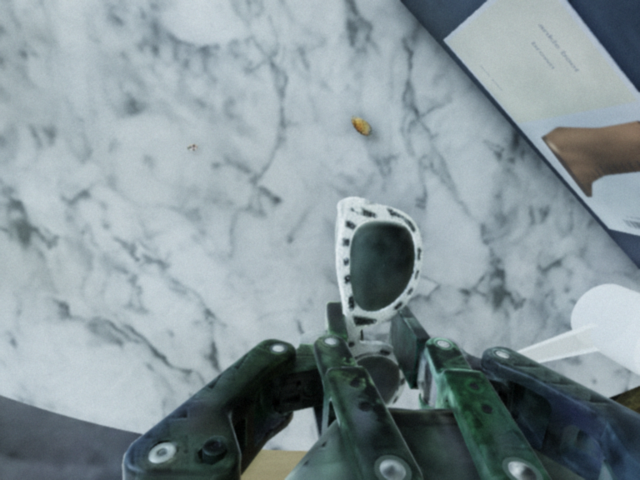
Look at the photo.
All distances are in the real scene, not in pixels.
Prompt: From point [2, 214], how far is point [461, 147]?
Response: 27.3 centimeters.

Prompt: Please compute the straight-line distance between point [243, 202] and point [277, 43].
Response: 9.0 centimeters.

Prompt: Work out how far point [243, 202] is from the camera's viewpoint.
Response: 20.3 centimeters.

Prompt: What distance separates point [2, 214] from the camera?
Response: 19.7 centimeters.

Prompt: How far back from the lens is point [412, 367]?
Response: 13.4 centimeters.

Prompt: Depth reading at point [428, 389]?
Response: 12.2 centimeters.

